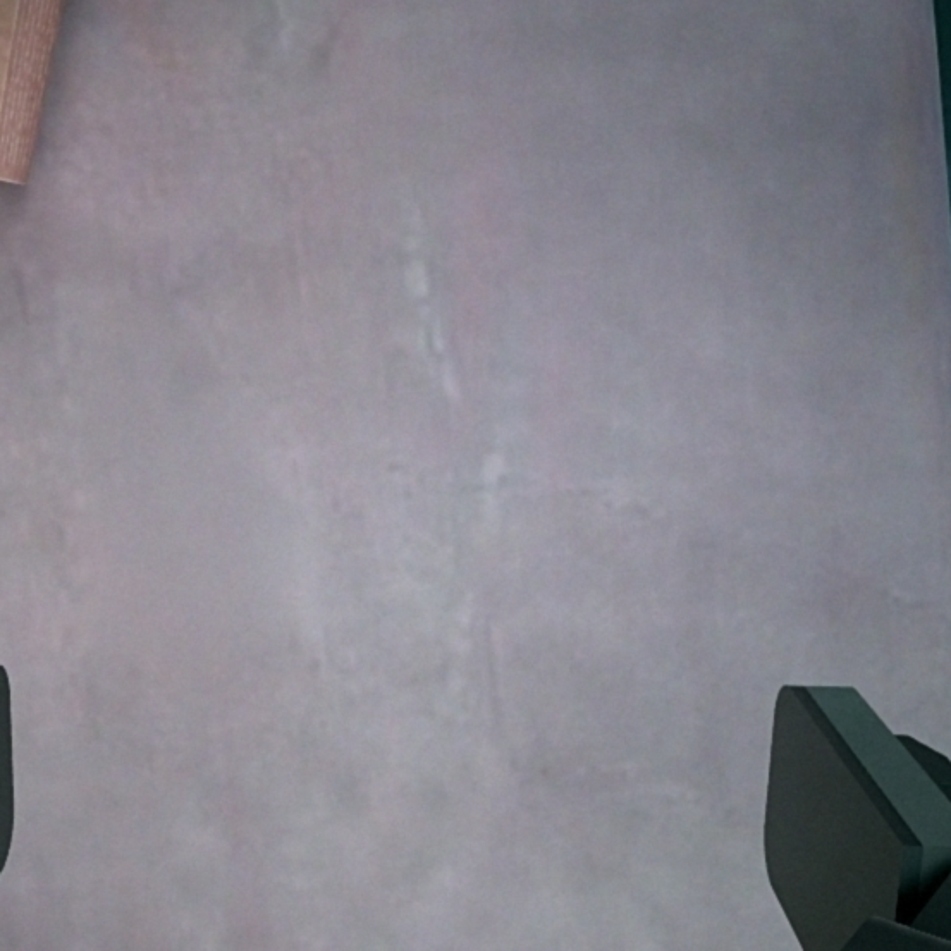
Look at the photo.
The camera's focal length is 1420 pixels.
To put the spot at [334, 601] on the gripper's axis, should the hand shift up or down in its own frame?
down
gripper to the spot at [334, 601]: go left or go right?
left
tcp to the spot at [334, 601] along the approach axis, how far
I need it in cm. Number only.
27
